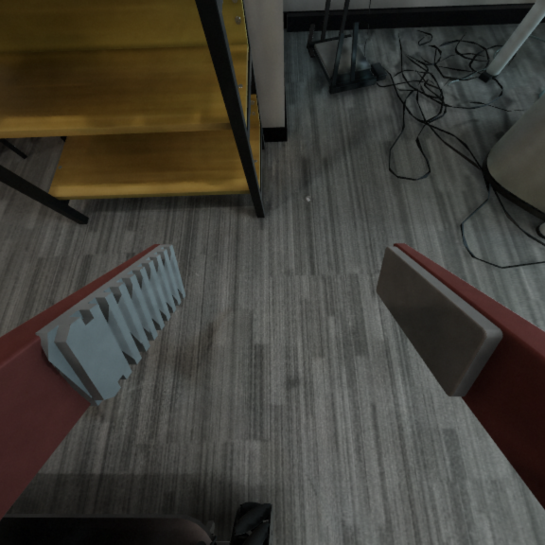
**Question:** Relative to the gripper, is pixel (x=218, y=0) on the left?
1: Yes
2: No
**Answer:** 1

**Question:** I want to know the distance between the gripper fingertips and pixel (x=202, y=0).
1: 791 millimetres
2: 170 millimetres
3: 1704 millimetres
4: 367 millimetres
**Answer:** 4

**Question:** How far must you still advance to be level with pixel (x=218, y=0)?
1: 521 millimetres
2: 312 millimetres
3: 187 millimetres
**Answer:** 2

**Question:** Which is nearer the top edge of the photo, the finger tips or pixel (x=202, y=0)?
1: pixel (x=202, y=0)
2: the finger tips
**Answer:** 1

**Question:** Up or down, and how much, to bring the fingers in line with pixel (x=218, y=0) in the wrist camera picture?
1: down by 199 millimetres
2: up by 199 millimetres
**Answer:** 2

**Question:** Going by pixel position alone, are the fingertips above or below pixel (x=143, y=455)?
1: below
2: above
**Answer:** 2

